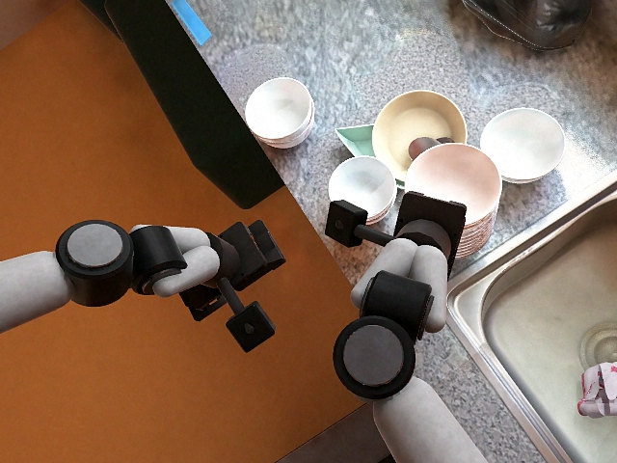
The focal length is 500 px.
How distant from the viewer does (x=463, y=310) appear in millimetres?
771

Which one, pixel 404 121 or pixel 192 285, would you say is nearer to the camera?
pixel 192 285

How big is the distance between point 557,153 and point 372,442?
35.66 inches

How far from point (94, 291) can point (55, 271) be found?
1.48 inches

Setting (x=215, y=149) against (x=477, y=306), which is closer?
(x=477, y=306)

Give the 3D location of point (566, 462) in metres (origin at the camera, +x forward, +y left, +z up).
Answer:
(0.679, -0.353, -0.316)

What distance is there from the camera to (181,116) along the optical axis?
150.6cm

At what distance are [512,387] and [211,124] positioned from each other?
3.584 ft

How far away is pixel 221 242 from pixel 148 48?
1.304 meters

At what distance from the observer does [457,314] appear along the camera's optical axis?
771 mm

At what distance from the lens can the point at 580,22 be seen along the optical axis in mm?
793

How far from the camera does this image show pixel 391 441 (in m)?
0.367

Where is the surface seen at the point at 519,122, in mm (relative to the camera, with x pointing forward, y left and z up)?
(775, -329, 170)

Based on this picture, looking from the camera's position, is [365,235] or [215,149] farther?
[215,149]

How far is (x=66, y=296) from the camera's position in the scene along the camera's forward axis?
42.7cm

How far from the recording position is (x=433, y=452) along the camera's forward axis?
1.142ft

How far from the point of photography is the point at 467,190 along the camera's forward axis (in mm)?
660
